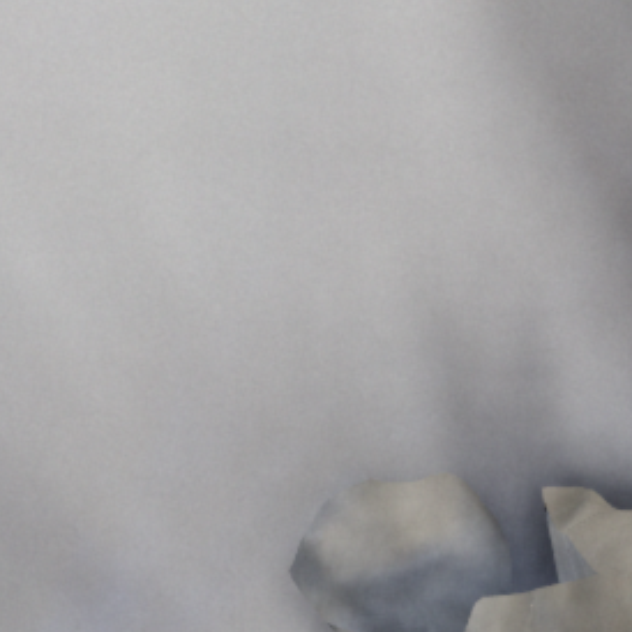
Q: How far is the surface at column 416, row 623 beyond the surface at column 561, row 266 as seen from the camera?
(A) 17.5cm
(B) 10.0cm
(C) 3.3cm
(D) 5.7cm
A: (C)
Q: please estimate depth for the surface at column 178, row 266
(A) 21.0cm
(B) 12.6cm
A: (B)
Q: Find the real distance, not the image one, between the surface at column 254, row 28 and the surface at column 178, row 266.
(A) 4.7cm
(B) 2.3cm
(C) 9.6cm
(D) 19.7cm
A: (A)
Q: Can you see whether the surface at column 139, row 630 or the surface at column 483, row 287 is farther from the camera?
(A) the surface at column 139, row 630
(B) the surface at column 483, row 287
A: (A)
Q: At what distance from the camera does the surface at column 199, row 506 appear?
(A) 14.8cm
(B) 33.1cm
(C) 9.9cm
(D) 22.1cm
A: (A)
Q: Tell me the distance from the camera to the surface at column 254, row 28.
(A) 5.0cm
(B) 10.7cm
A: (B)
